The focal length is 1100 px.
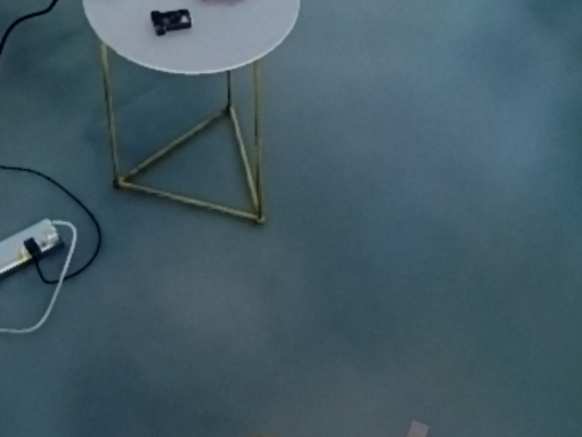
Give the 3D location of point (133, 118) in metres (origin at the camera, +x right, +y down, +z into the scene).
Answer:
(-0.463, -0.293, 3.283)

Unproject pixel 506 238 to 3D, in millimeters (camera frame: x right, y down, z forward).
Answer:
(605, 56, 3071)

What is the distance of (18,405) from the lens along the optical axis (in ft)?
8.956

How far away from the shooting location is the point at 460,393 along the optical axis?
2.782 metres

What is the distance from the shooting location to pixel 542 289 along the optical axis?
2.974 metres

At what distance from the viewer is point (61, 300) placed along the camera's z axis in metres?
2.909

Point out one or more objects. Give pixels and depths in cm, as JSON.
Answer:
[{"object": "white round side table", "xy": [233, 37], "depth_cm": 255.3}]

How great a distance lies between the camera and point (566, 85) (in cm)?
342.7

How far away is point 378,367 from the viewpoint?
110.98 inches

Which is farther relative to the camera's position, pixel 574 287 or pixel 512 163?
pixel 512 163

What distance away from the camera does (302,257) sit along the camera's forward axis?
301.2 centimetres

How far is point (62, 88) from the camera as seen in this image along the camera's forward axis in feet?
10.970

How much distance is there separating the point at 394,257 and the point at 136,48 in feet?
3.107

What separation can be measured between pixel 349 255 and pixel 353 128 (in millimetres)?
461

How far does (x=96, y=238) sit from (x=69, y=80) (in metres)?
0.593

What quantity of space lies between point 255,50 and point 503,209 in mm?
978

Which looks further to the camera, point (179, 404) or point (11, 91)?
point (11, 91)

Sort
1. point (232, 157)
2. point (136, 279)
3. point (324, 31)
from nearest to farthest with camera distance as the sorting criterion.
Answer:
point (136, 279), point (232, 157), point (324, 31)
